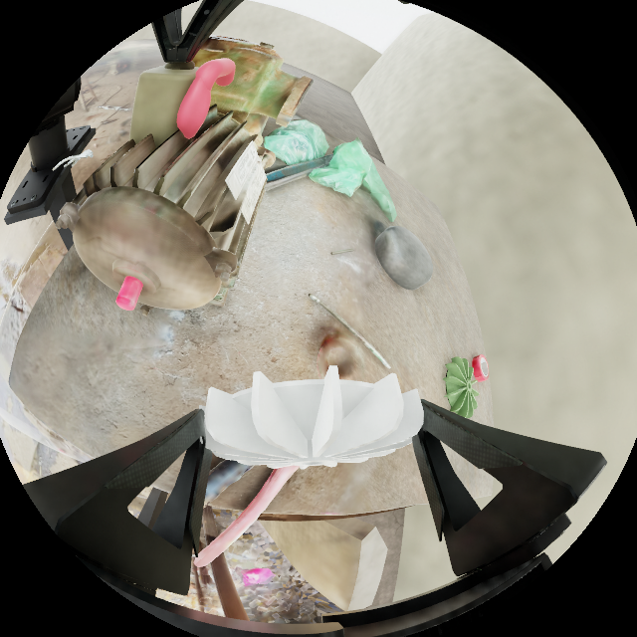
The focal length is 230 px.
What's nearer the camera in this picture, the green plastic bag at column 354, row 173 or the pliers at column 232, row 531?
The pliers
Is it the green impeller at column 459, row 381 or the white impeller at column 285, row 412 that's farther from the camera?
The green impeller
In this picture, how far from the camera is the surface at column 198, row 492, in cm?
About 6.4 cm
